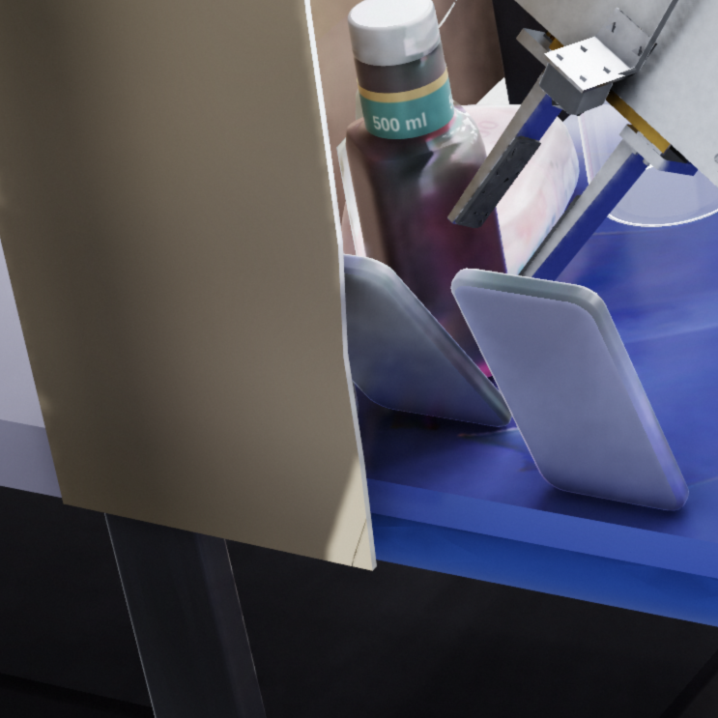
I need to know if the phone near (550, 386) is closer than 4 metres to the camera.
yes

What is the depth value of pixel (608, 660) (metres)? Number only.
2.25

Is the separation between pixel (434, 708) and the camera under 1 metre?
no

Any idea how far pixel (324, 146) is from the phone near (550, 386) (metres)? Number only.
0.15

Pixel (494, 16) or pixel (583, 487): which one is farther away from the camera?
pixel (494, 16)

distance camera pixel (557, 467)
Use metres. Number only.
1.97

